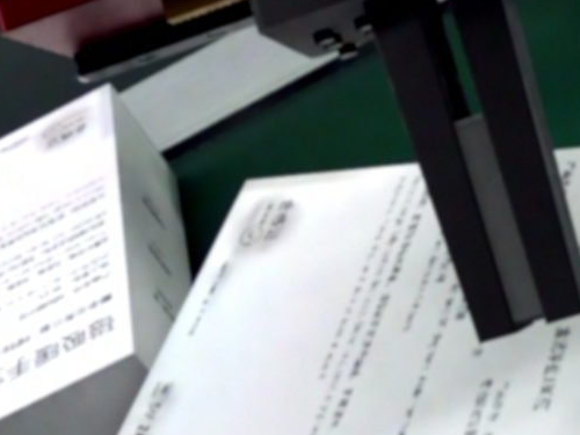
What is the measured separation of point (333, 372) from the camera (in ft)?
1.023

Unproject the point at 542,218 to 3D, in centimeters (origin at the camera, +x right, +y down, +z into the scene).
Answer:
(4.2, 0.0, 23.3)

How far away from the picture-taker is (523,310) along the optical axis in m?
0.235

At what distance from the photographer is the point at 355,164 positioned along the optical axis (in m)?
0.438

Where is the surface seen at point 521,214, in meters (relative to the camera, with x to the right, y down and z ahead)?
(0.039, -0.001, 0.234)

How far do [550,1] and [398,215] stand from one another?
0.143 meters

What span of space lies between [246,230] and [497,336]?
138mm

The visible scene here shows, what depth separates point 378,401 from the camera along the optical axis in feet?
0.981

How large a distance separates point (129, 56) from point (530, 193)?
0.087 metres

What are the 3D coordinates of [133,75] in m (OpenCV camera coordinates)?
(-0.060, -0.055, 0.549)

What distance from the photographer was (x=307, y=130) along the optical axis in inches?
18.23

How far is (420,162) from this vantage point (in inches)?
9.41

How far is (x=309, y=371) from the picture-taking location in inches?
12.43

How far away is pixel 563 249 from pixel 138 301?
6.53 inches

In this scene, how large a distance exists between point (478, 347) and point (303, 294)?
54 millimetres

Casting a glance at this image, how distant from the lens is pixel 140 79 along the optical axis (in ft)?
1.787

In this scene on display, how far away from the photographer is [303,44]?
0.263 metres
